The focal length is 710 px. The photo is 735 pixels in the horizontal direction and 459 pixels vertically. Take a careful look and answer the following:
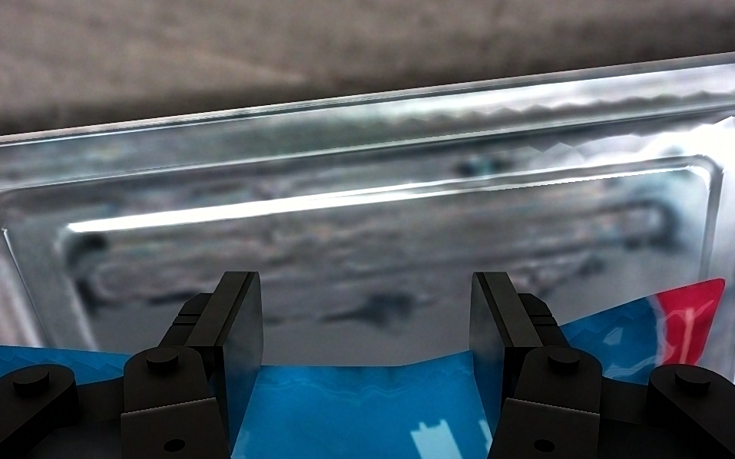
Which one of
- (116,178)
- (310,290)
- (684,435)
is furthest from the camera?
(310,290)

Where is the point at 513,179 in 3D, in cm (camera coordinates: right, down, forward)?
(4.0, -1.4, 19.5)

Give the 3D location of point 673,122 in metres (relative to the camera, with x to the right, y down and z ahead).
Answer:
(0.081, -0.028, 0.189)

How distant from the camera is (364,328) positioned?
21.9 cm

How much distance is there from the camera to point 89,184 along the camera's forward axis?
0.636 ft

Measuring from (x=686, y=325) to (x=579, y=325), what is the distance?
0.86 inches

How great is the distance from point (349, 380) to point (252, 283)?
0.103 feet

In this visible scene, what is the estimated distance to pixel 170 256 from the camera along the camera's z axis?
20.5 centimetres

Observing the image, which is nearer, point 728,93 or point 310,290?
point 728,93

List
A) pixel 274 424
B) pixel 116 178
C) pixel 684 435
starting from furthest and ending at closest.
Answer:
pixel 116 178, pixel 274 424, pixel 684 435

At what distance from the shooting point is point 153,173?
0.185 meters

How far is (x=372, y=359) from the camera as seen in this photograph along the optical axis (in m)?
0.224

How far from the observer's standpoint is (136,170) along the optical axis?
174 mm

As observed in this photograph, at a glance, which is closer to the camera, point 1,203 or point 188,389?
point 188,389

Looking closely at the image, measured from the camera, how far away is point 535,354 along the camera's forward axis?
0.116 metres

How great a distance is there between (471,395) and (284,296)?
0.253 feet

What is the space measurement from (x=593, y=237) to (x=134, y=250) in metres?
0.131

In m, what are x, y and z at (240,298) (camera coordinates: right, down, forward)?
(-0.025, 0.013, 0.140)

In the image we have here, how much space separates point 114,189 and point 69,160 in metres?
0.024

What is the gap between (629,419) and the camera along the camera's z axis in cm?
10.7

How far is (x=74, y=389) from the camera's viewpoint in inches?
4.28
